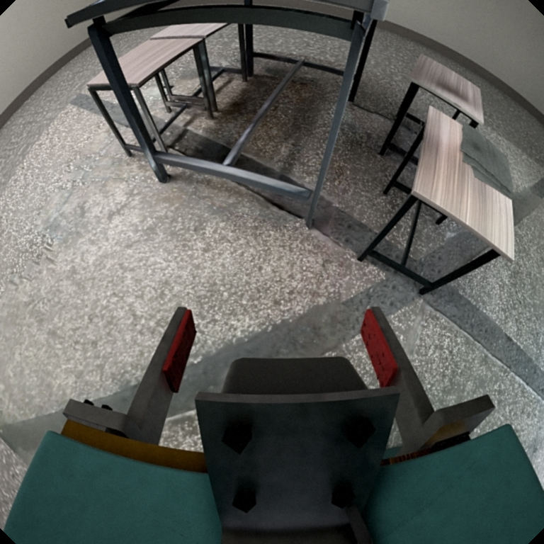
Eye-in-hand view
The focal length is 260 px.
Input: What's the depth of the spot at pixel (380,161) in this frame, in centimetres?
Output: 101.8
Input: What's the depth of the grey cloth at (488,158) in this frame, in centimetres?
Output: 49.1
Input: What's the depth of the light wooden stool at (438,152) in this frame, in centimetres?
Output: 48.8
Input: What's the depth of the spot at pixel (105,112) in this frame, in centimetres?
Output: 73.1
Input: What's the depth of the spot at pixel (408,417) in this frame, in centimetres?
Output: 7.4
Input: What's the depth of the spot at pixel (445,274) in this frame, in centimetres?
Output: 85.7
